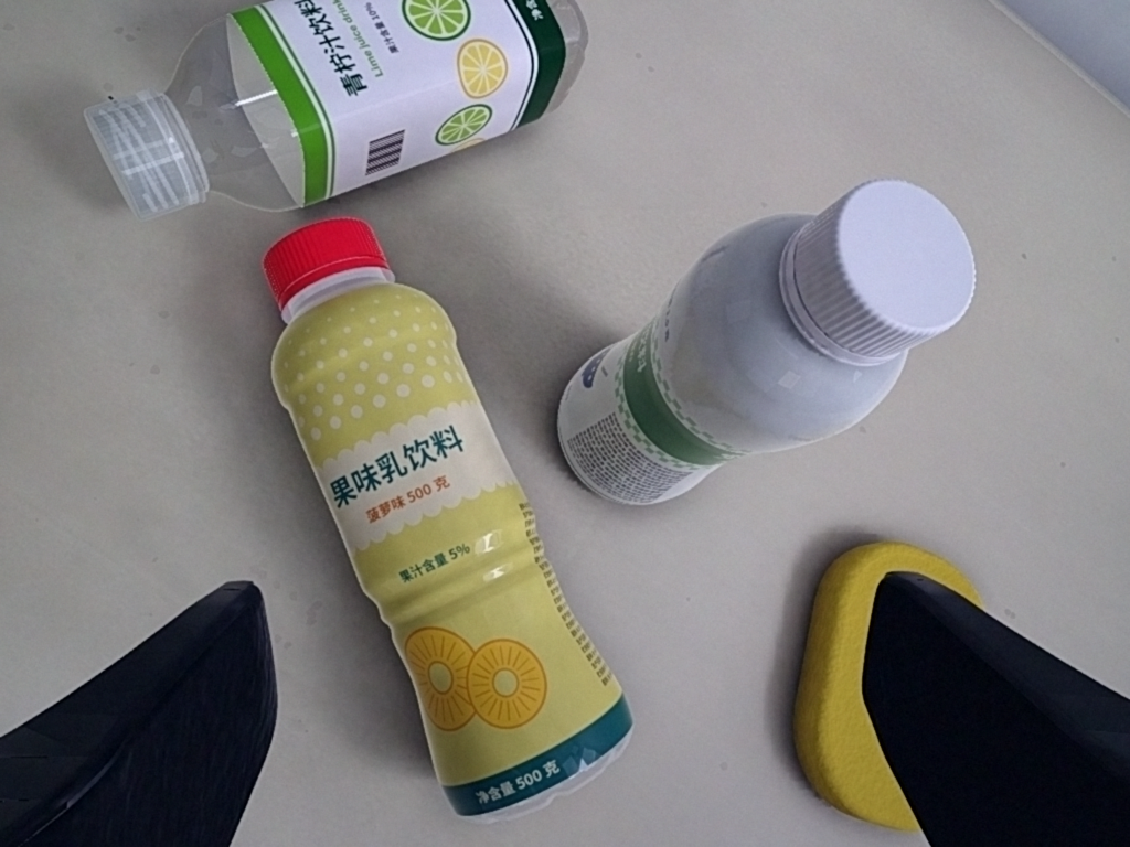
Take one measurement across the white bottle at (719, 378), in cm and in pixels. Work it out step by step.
Actual size ≈ 5.3 cm
Opposite edges: (666, 297), (768, 452)
Apparent size = √((768 − 666)² + (452 − 297)²) = 186 px
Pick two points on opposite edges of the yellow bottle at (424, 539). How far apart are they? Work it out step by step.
Actual size ≈ 5.8 cm
Opposite edges: (354, 569), (526, 498)
Apparent size = √((526 − 354)² + (569 − 498)²) = 186 px
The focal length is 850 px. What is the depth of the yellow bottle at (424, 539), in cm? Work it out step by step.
Depth = focal length × actual size / apparent size = 850 × 5.8 / 186 = 26.5 cm
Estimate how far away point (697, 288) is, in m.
0.225
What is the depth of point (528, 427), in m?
0.339
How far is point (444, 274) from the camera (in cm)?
34.4
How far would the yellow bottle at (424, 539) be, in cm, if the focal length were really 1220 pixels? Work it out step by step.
Depth = focal length × actual size / apparent size = 1220 × 5.8 / 186 = 38.0 cm
